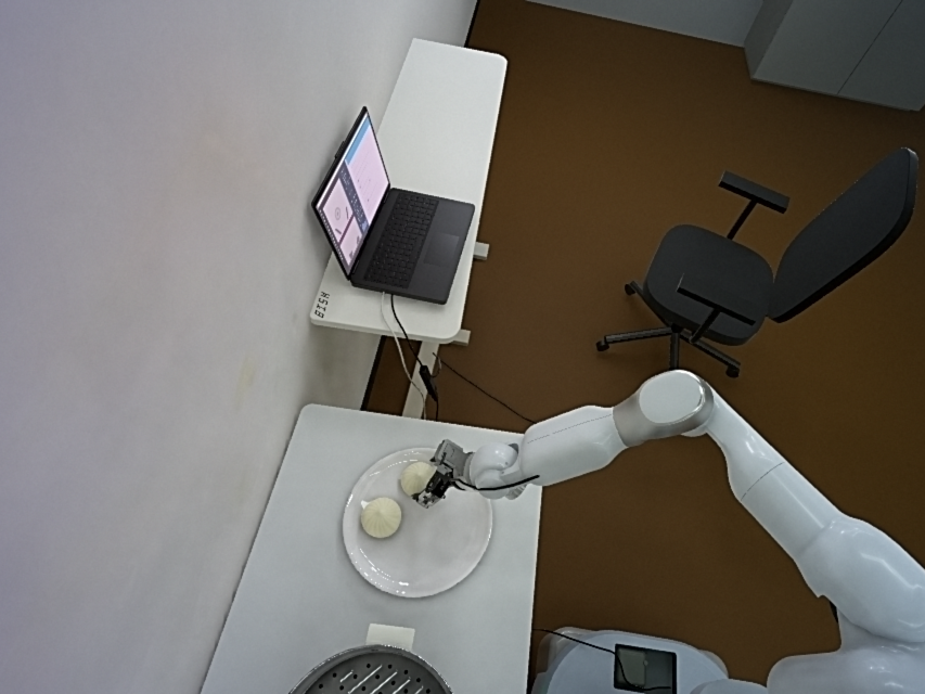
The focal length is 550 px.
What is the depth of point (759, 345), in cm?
257.7
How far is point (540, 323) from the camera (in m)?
2.456
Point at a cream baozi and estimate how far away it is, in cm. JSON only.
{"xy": [377, 516], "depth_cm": 115.6}
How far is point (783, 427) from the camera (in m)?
2.361
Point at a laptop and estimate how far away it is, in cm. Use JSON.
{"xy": [426, 251], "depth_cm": 140.9}
